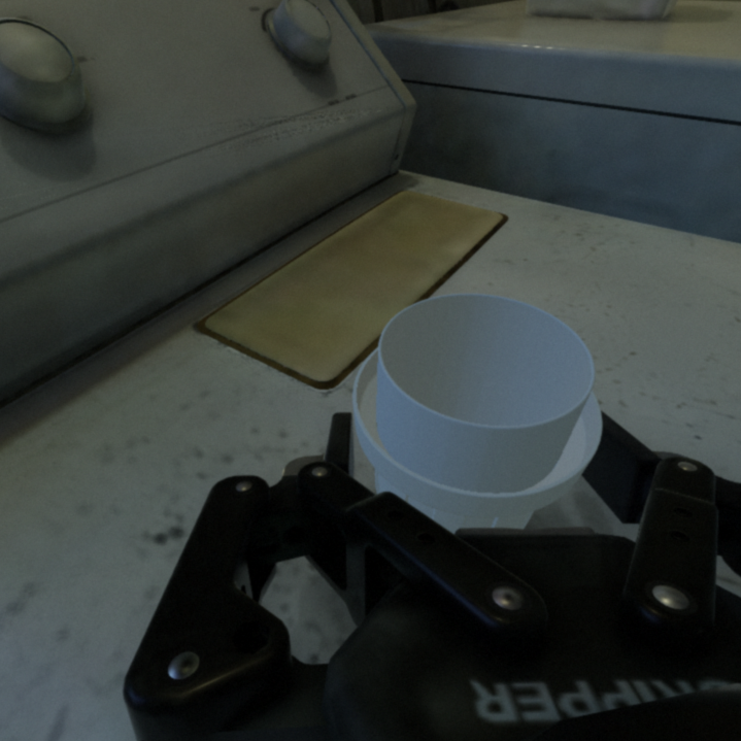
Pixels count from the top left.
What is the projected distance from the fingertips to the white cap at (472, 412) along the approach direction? Around 0.9 cm to go.
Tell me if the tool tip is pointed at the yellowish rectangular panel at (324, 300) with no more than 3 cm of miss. No
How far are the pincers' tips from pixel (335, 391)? Around 6.2 cm, I'd say.
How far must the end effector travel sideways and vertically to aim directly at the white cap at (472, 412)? The offset is 0.8 cm right and 0.1 cm up.
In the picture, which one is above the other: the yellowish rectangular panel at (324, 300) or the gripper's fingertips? In the picture, the yellowish rectangular panel at (324, 300) is above the gripper's fingertips.
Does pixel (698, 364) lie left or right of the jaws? Looks like right.
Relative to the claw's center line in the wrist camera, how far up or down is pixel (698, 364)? I'd say 0.7 cm up.
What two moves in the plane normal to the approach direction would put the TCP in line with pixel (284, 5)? Move 8.6 cm left and 19.4 cm up.
